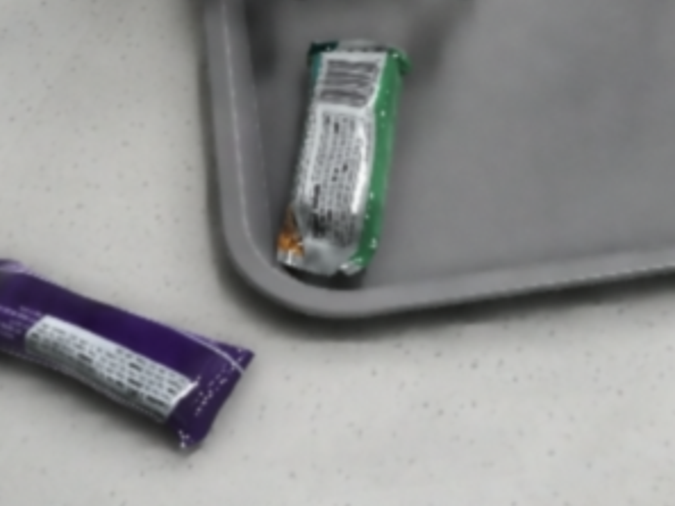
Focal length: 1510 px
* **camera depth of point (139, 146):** 71.8cm
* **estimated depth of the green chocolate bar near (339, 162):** 66.1cm
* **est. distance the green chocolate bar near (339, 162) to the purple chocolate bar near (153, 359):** 12.0cm
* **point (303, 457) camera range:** 60.9cm
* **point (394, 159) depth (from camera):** 69.6cm
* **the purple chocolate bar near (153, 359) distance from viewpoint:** 61.9cm
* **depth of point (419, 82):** 72.5cm
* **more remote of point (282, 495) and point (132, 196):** point (132, 196)
